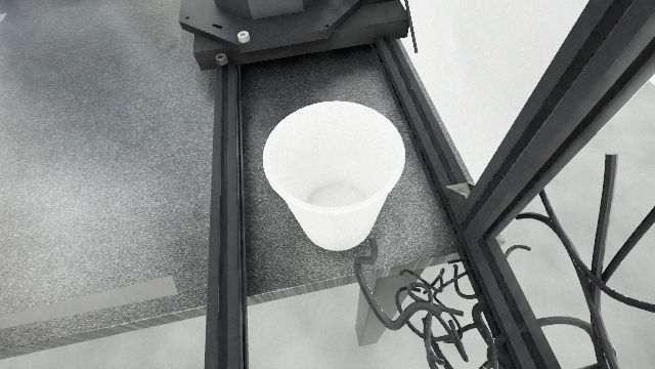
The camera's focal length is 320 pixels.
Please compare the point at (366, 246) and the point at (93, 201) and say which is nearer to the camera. The point at (366, 246) is in front.
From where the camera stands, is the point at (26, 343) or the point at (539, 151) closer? Going with the point at (539, 151).
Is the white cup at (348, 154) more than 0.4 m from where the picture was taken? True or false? false
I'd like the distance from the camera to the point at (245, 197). 0.253 m from the camera.
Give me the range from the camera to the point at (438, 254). Close to 0.219 m.
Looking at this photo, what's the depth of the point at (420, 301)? Somewhere near 0.182 m.
